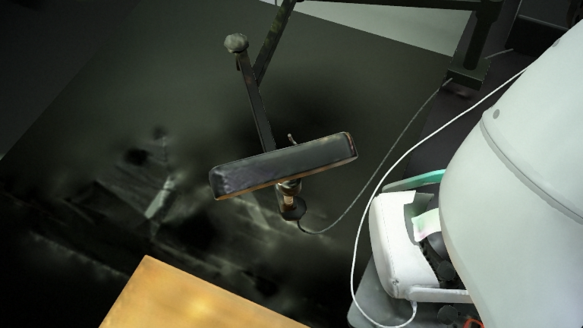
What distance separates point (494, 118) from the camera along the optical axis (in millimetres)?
364

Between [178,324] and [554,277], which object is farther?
[178,324]

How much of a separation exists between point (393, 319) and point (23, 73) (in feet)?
6.013

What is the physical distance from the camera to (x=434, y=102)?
1.192 metres

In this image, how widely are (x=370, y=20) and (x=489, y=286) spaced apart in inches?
80.86

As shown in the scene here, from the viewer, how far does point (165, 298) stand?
0.979 m

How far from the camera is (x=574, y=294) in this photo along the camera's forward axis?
0.353 meters

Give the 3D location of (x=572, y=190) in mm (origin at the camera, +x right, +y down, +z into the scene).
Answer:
(148, 14, 326)

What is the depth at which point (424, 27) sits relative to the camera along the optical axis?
2244 mm

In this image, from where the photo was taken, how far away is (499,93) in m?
1.205

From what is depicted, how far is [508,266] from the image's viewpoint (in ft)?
1.165

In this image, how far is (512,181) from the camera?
342 millimetres

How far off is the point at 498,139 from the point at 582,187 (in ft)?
0.171

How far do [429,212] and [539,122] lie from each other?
24.10 inches

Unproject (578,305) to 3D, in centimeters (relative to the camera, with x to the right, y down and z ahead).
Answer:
(16.5, 8.1, 35.6)

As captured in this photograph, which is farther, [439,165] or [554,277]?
[439,165]

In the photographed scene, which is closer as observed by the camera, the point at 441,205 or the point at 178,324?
the point at 441,205

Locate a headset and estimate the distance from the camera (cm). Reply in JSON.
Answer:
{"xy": [404, 231], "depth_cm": 94.3}
